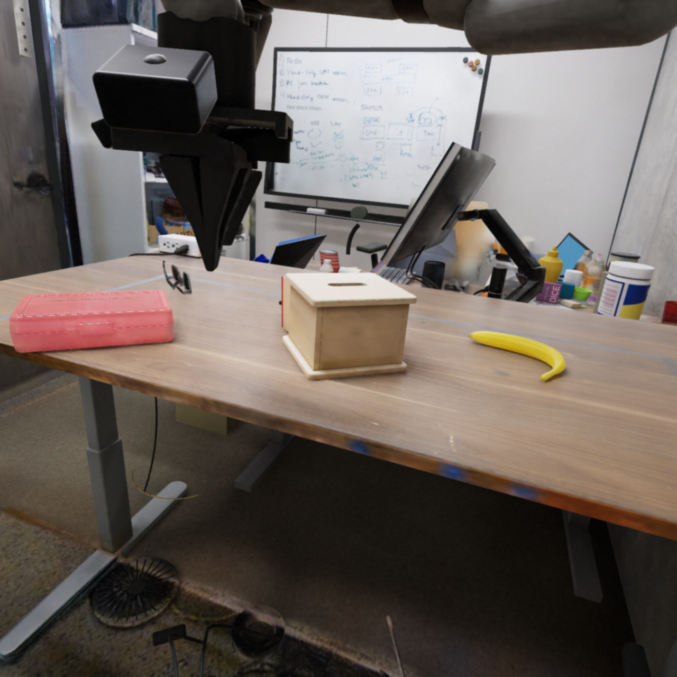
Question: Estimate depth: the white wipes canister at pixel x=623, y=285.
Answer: 1.250 m

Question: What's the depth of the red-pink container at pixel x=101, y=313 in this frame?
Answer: 0.648 m

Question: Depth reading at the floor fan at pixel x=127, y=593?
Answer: 1.245 m

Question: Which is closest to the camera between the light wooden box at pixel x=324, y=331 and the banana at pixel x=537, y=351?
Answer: the light wooden box

